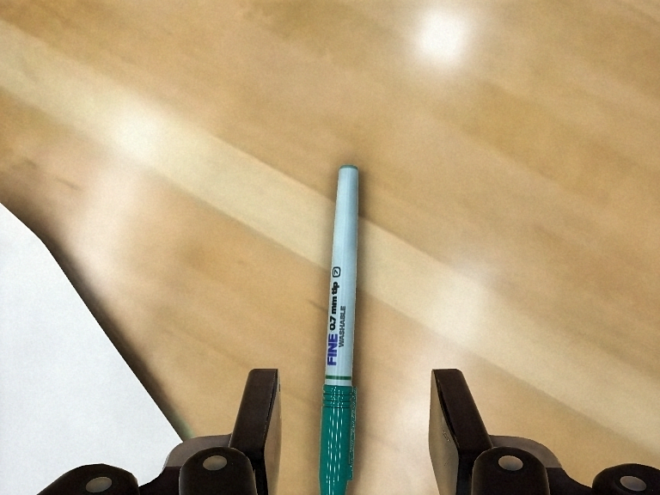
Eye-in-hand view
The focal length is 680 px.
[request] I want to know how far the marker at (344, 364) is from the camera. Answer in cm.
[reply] 26.3 cm
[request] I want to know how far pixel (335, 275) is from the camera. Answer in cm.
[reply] 26.9 cm
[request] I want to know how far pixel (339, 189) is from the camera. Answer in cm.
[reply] 27.6 cm
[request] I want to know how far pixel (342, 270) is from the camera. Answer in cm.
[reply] 26.9 cm
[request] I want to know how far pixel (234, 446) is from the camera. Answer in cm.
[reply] 12.5 cm
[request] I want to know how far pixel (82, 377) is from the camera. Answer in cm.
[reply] 26.4 cm
